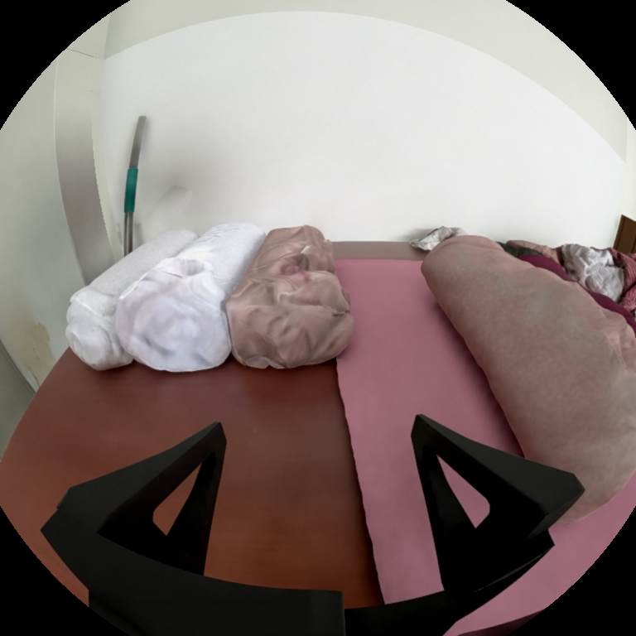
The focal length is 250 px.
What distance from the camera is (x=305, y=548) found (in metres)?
0.113

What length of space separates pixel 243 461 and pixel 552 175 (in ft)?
3.568

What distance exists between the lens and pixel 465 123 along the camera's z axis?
439mm

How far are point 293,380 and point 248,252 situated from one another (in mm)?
196

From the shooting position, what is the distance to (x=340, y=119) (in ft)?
1.449

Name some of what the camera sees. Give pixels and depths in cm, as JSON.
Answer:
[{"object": "metal handle", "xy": [127, 248], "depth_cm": 44.4}, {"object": "rolled white towel", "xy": [185, 326], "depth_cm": 21.7}]

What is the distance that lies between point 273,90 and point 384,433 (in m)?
0.634

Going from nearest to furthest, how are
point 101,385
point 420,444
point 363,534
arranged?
point 420,444, point 363,534, point 101,385

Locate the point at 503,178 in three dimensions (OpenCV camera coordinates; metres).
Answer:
(0.536, -0.404, 0.521)

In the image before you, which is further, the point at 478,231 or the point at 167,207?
the point at 478,231

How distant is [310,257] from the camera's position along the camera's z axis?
27.0 centimetres

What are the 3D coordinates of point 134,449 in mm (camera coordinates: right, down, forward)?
(-158, 113, 158)

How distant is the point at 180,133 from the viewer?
1.353ft

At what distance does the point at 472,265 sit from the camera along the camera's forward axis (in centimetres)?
24.1

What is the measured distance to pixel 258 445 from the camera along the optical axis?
6.99 inches

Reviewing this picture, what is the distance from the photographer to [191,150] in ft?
1.448

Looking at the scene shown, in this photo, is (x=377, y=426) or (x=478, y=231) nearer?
(x=377, y=426)

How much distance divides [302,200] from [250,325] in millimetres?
437
